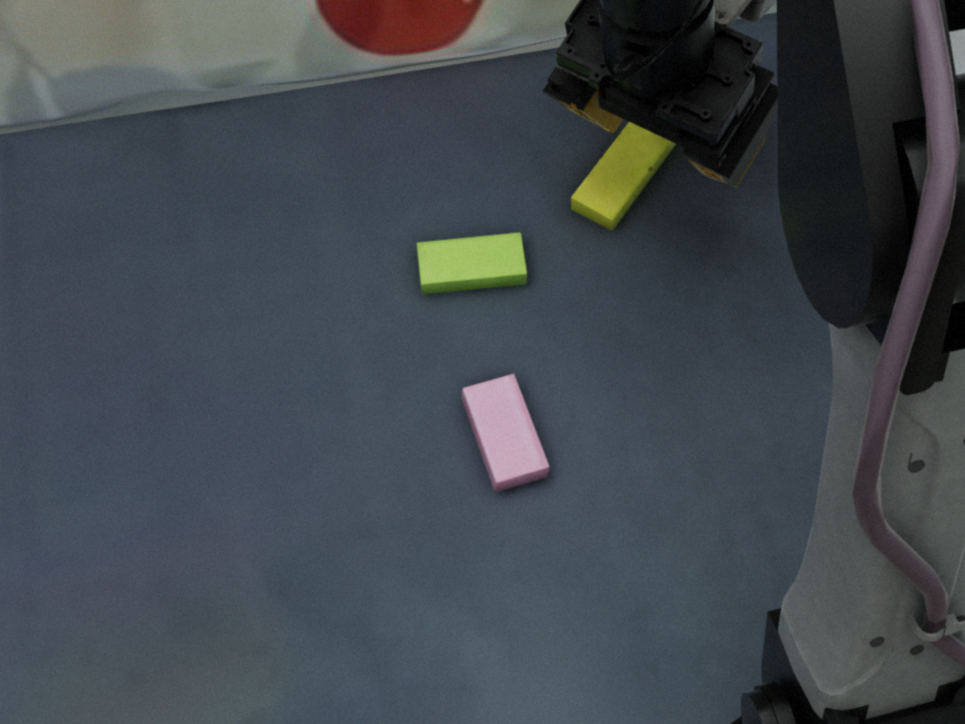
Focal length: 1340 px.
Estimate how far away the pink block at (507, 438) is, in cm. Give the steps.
Actual size ≈ 6.4 cm
Edges: (487, 380), (523, 483)
Size in the image = √((523 - 487)² + (483 - 380)²) = 109 px
Depth = focal length · actual size / size in the image = 1340 · 6.4 / 109 = 78.7 cm
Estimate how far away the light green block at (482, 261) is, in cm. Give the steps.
Actual size ≈ 6.2 cm
Edges: (419, 268), (524, 258)
Size in the image = √((524 - 419)² + (268 - 258)²) = 105 px
Depth = focal length · actual size / size in the image = 1340 · 6.2 / 105 = 79.1 cm
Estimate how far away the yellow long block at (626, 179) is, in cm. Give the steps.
Actual size ≈ 3.2 cm
Edges: (600, 159), (641, 190)
Size in the image = √((641 - 600)² + (190 - 159)²) = 51 px
Depth = focal length · actual size / size in the image = 1340 · 3.2 / 51 = 84.1 cm
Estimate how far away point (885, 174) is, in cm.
33.7
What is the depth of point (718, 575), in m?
0.713
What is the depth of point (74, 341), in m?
0.765
